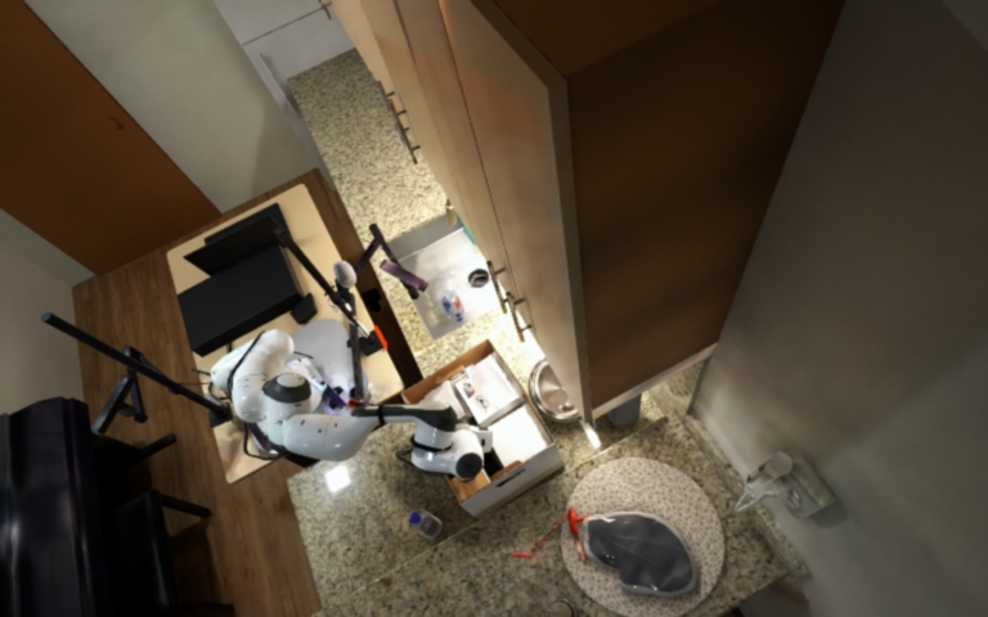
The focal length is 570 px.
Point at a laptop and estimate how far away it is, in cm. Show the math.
Position in the image: (241, 244)
Endpoints: (196, 267), (286, 222)
Apparent span = √((286 − 196)² + (267 − 222)²) = 101 px
Real span ≈ 41.6 cm
Distance = focal length × real span / apparent span = 570 × 41.6 / 101 = 234.8 cm
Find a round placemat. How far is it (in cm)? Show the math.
Position in the image: (683, 499)
Endpoints: (560, 537), (723, 537)
Apparent span = 723 − 560 = 163 px
Real span ≈ 43.4 cm
Distance = focal length × real span / apparent span = 570 × 43.4 / 163 = 151.8 cm
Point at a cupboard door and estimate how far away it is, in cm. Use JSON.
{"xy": [398, 43], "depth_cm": 109.4}
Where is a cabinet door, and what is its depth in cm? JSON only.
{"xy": [510, 124], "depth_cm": 62.8}
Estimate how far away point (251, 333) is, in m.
2.252
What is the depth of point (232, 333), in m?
2.213
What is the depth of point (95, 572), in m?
2.147
